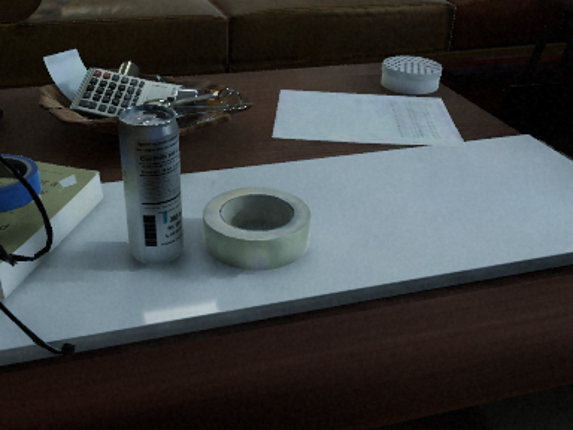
What's the range from the camera to point x=397, y=411 (cm)?
Answer: ~76.7 centimetres
Length of the straight line joining the whitish tape roll at pixel x=249, y=244 and the white paper sheet at pixel x=367, y=109 (cm)?
Answer: ~51.0 centimetres
Which is further off, the silver can at pixel x=160, y=172 or the white paper sheet at pixel x=367, y=109?
Answer: the white paper sheet
How far does the wooden bowl at pixel x=54, y=100 lie from the point of view of this shot (cm)?
Answer: ~95.7 centimetres
